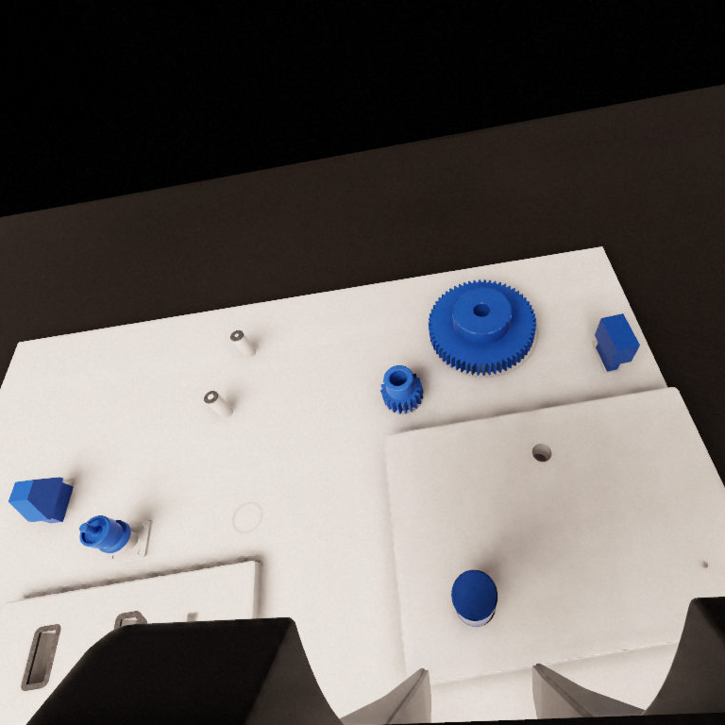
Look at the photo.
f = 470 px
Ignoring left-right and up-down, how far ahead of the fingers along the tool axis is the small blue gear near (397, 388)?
approximately 0.121m

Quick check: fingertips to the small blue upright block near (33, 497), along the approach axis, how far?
approximately 0.087m

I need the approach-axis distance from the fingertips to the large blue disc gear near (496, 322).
approximately 0.149m

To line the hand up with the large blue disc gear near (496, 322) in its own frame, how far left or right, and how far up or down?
0.017m right / 0.074m up

